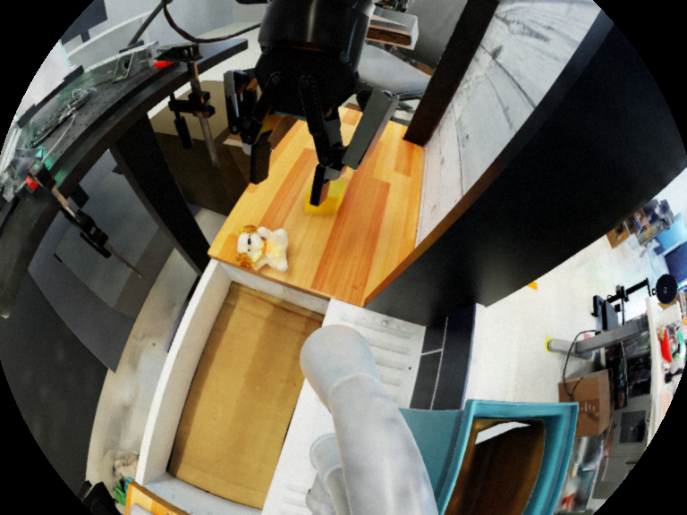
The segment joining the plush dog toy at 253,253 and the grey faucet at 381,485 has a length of 10 in.
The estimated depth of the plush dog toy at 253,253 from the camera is 10 in.
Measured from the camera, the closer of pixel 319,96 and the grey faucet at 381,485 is the grey faucet at 381,485.
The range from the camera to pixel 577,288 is 45 in.
